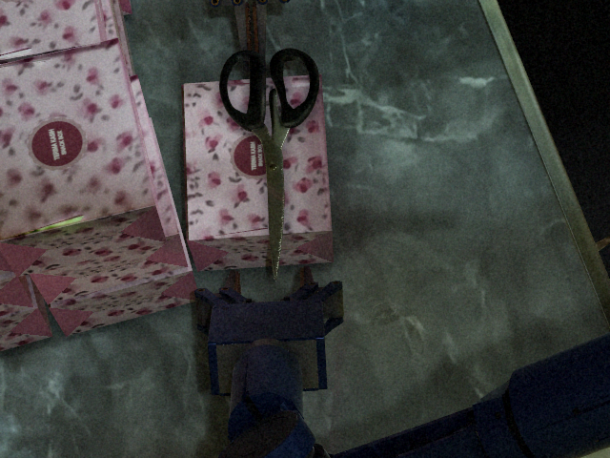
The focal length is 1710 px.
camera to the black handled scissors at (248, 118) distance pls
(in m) 1.39
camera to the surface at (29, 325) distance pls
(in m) 1.37
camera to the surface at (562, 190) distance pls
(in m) 1.44
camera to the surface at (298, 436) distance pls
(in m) 1.03
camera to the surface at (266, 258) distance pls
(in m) 1.41
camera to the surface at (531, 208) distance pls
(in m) 1.44
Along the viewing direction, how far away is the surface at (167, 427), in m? 1.37
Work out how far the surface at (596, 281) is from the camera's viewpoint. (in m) 1.41
